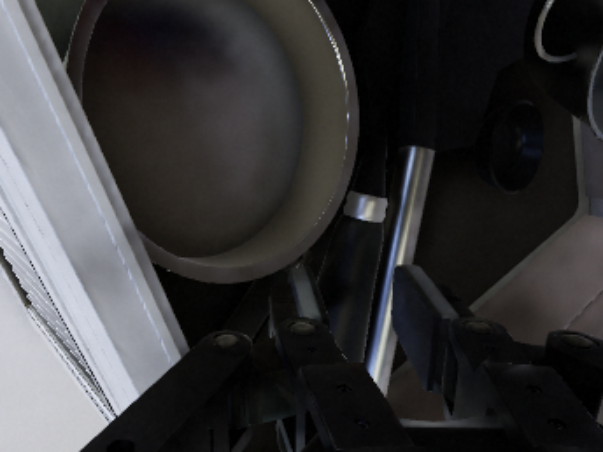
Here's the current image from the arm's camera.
Question: Is the black utensil at [344, 279] at a shallower depth than pixel [39, 342]? Answer yes or no.
Answer: Yes.

Question: Guess how far pixel [517, 426] is from the lens. [cm]
Answer: 8.9

Question: How far is pixel [586, 81] from me, looking through this camera? [cm]
Answer: 19.1

Question: how far pixel [517, 426] from the black utensil at [344, 279]
[cm]
Answer: 8.8

Question: quick check: pixel [253, 396] or pixel [204, 149] closer to cam?
Answer: pixel [253, 396]

Question: What distance is pixel [491, 351] from the camera at? [cm]
Answer: 12.1

